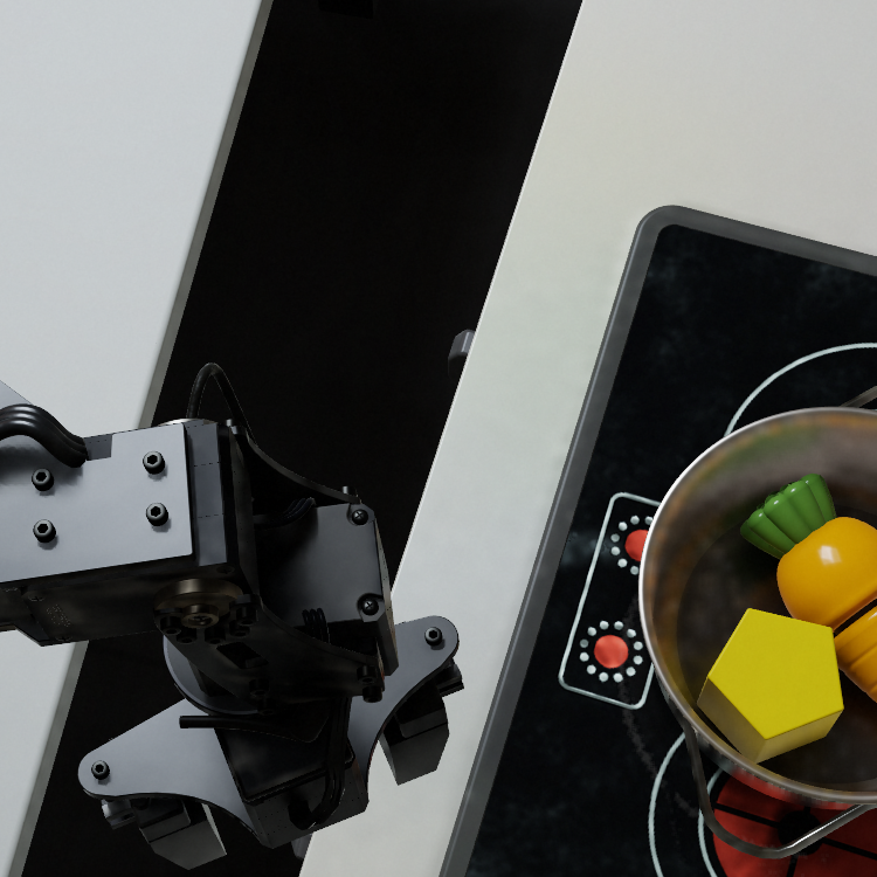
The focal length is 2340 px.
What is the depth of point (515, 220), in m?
0.819
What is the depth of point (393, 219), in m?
1.434
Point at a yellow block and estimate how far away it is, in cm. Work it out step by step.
Pixel: (777, 686)
Edge pixels: (721, 652), (835, 721)
Size in pixels = √((835 − 721)² + (721 − 652)²) = 133 px
True size ≈ 4.0 cm
Distance from the camera = focal length × true size / size in pixels = 2340 × 4.0 / 133 = 70.4 cm
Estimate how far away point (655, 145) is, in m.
0.822
